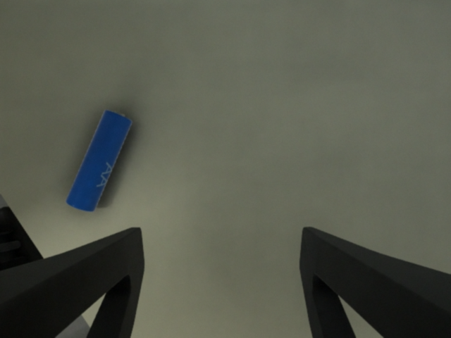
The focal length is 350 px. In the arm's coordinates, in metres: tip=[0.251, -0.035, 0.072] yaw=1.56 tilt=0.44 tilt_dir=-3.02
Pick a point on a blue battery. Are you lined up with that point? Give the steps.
Blue battery: at (105, 150)
Going straight down, the gripper lands at: (232, 225)
Offset right in the picture: about -0.059 m
Offset up in the picture: about 0.036 m
Picture right, in the arm's axes = (cos(yaw), sin(yaw)) = (cos(1.56), sin(1.56)) = (0.011, 1.000)
Picture up, in the arm's axes = (-sin(yaw), cos(yaw)) = (-1.000, 0.011)
Move = offset right * picture right + offset up * picture up = -0.059 * (0.011, 1.000) + 0.036 * (-1.000, 0.011) = (-0.037, -0.059) m
Goal = tip + move = (0.251, -0.035) + (-0.037, -0.059) = (0.214, -0.094) m
Length of the move = sqrt((-0.037)^2 + (-0.059)^2) = 0.070 m
Lined up (within 0.02 m)? 0.070 >= 0.02, so no
